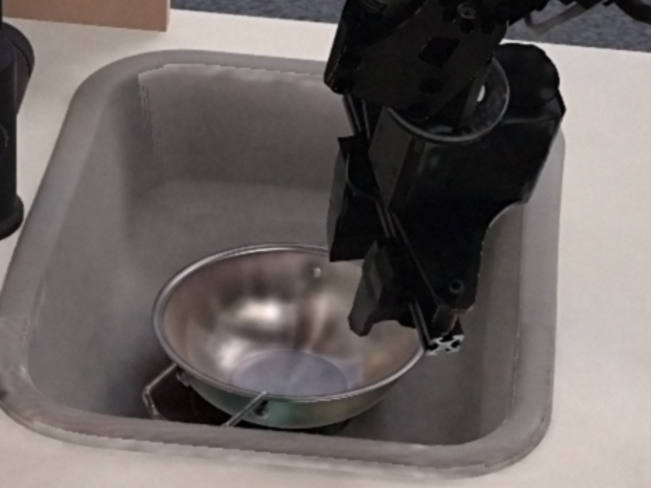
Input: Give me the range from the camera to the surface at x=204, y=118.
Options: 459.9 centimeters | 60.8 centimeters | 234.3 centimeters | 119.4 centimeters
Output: 119.4 centimeters
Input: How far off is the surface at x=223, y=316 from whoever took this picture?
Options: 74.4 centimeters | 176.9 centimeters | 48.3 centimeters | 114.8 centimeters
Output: 114.8 centimeters
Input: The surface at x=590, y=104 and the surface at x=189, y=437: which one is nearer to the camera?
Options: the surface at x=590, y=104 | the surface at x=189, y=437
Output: the surface at x=189, y=437
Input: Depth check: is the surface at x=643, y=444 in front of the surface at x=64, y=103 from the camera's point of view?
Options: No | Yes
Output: Yes
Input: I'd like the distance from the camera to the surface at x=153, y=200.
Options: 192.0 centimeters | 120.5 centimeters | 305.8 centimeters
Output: 120.5 centimeters
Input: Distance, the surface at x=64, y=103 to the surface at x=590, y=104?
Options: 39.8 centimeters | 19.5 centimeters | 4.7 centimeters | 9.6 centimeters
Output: 19.5 centimeters
